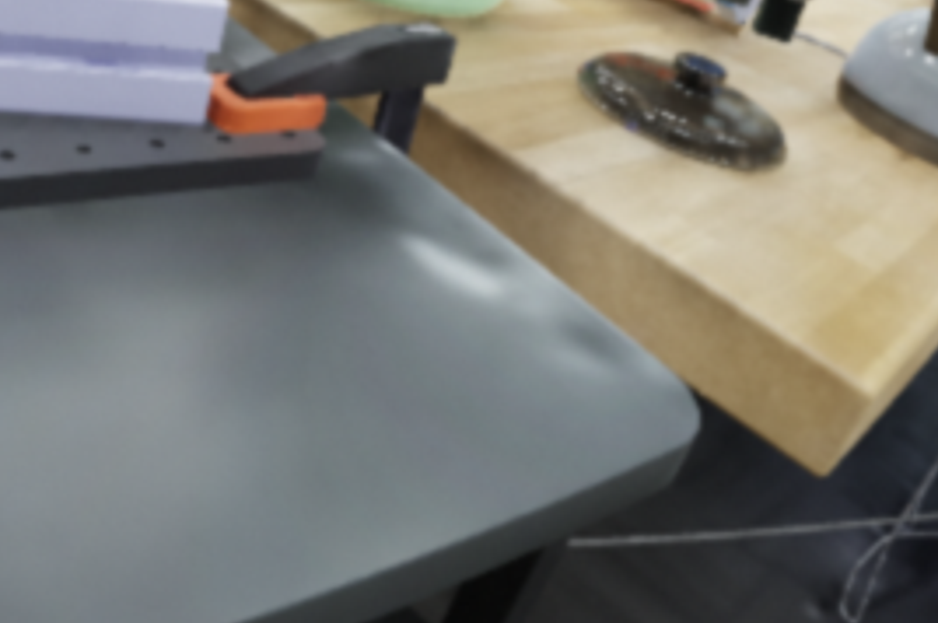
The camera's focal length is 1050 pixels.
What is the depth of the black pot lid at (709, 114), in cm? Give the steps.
Actual size ≈ 11.8 cm
Opposite edges: (592, 56), (786, 153)
Size in the image = √((786 − 592)² + (153 − 56)²) = 217 px
Distance from the camera = focal length × actual size / size in the image = 1050 × 11.8 / 217 = 57.1 cm
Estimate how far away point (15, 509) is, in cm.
19.6
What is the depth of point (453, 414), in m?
0.264
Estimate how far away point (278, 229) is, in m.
0.324
